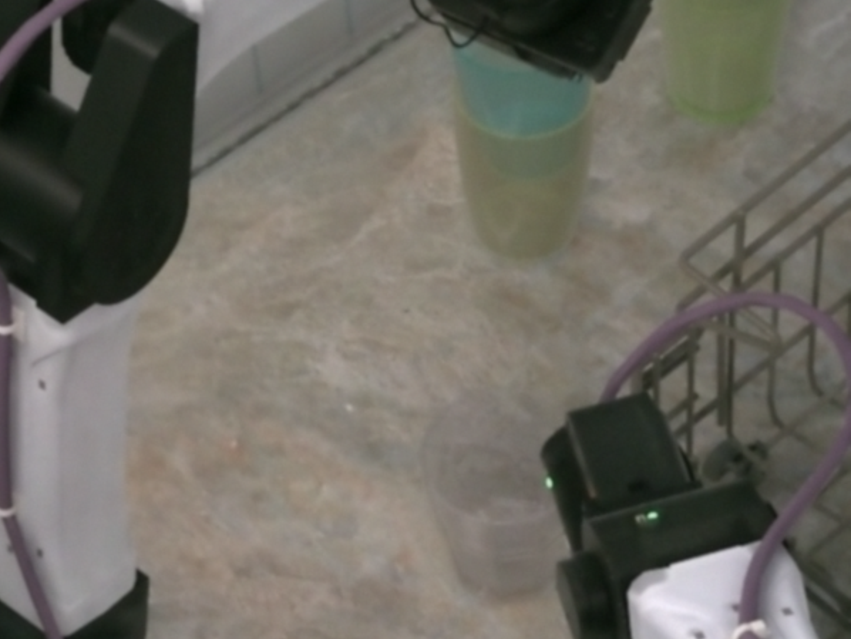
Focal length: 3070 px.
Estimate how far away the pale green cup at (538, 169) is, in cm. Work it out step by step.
Actual size ~ 6.9 cm
Edges: (459, 168), (589, 171)
Apparent size = sqrt((589 - 459)**2 + (171 - 168)**2) = 130 px
Distance from the camera = focal length * actual size / apparent size = 3070 * 6.9 / 130 = 162.9 cm
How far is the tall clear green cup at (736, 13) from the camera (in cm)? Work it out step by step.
Actual size ~ 7.2 cm
Edges: (659, 21), (789, 9)
Apparent size = sqrt((789 - 659)**2 + (21 - 9)**2) = 131 px
Distance from the camera = focal length * actual size / apparent size = 3070 * 7.2 / 131 = 168.7 cm
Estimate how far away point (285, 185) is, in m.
1.743
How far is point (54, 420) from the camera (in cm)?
129.9
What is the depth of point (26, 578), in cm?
135.6
